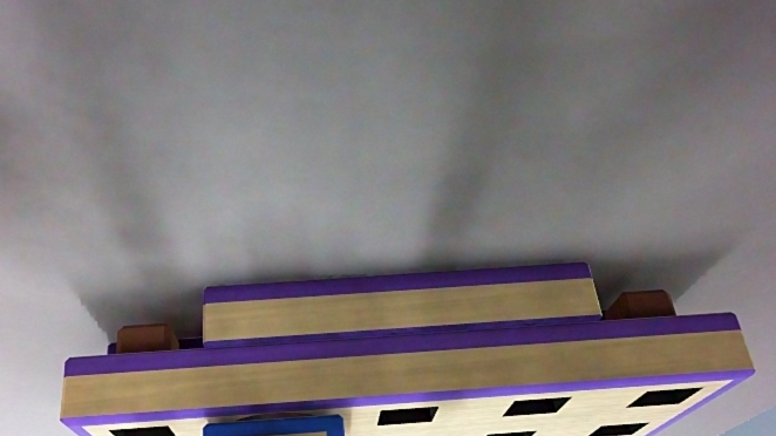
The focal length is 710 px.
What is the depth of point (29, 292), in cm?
17.2
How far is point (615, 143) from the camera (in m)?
0.134
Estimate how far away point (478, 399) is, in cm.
16.6
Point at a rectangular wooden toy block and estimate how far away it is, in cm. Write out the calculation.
Pixel: (395, 297)
Endpoints: (203, 317), (595, 291)
Apparent size = sqrt((595 - 203)**2 + (317 - 291)**2) = 393 px
Physical size ~ 9.5 cm
Depth = focal length * physical size / apparent size = 710 * 9.5 / 393 = 17.2 cm
